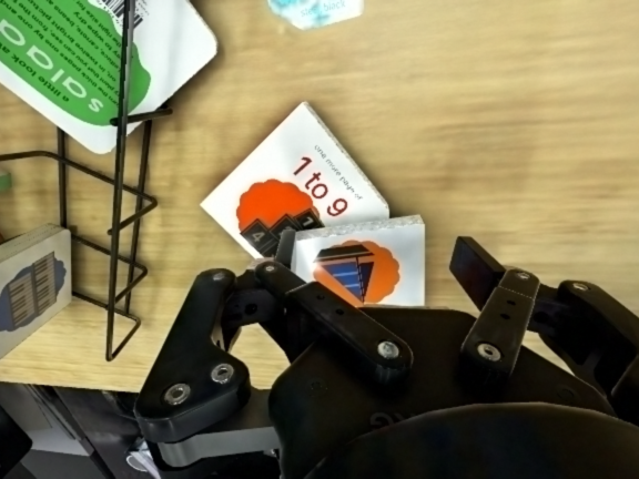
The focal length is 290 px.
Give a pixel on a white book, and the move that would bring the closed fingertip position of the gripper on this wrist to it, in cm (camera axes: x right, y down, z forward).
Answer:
[316,165], offset (-3.2, -4.5, 0.7)

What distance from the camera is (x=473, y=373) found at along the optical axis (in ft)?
0.233

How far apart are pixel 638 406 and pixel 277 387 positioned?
87 mm

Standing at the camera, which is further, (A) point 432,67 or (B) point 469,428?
(A) point 432,67

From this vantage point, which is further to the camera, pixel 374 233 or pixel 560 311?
pixel 374 233

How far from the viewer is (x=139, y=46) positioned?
15.2 cm

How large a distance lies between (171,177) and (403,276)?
0.586 ft

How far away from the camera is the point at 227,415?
6.8 cm

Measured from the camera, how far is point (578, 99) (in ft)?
0.503

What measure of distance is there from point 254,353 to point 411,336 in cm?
23.3

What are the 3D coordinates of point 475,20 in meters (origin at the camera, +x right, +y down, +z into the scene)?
(0.079, -0.111, 0.145)

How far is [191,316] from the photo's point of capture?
0.287 feet

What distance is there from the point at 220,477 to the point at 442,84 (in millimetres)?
522

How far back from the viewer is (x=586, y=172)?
16.9 centimetres

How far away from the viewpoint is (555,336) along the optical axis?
112mm

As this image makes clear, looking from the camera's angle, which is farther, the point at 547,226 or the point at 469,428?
the point at 547,226

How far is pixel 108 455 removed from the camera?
1.801ft

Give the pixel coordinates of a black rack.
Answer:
(128, 16)

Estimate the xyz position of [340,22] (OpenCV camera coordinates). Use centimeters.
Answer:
(1.1, -11.6, 15.4)
